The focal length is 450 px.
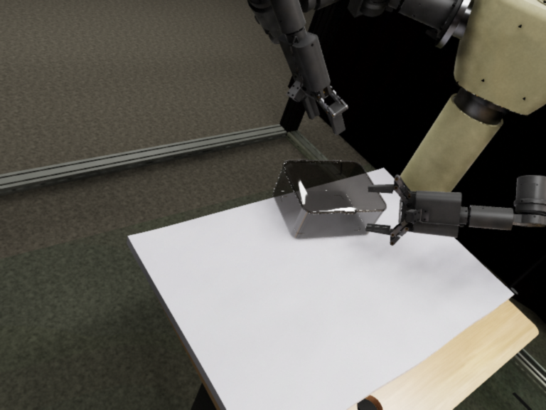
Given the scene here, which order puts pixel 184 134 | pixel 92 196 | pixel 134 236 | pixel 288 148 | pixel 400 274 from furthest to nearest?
pixel 288 148, pixel 184 134, pixel 92 196, pixel 400 274, pixel 134 236

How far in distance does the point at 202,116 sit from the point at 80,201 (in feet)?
2.972

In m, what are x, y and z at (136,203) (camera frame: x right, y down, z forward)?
(-0.579, -0.005, 1.916)

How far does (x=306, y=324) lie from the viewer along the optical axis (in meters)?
0.898

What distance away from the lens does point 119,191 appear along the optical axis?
1.940 m

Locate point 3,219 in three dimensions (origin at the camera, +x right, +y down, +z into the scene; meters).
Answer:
(-0.997, 0.054, 1.674)

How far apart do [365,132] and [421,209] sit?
5.547ft

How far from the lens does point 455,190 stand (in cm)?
229.8

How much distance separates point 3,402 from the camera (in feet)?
4.129

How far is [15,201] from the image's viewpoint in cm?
174.7

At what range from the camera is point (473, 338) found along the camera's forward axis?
3.382ft

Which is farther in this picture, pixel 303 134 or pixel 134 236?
pixel 303 134

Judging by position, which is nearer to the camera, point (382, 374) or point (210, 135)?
point (382, 374)

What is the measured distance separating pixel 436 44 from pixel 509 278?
59.27 inches

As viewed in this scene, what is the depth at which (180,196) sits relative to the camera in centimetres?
202.3

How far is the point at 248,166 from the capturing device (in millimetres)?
2317

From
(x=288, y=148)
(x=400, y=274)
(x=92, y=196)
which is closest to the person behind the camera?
(x=400, y=274)

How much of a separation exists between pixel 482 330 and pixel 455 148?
0.492 m

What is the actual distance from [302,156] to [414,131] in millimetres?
607

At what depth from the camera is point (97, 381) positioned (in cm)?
137.0

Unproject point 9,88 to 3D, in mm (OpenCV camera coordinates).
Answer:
(-1278, -564, 2199)

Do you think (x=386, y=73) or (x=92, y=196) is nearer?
(x=92, y=196)

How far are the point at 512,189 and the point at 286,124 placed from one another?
1189mm
